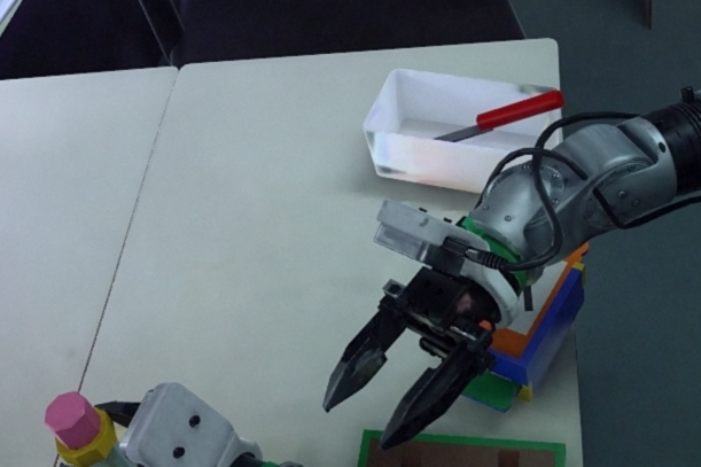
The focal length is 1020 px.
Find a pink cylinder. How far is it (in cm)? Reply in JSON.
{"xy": [61, 417], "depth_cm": 62.5}
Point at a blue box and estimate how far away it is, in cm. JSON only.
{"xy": [524, 368], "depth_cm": 70.3}
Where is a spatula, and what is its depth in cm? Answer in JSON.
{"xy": [516, 111], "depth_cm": 85.0}
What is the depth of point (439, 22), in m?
1.54
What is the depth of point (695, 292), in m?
1.71
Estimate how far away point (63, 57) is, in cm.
203.3
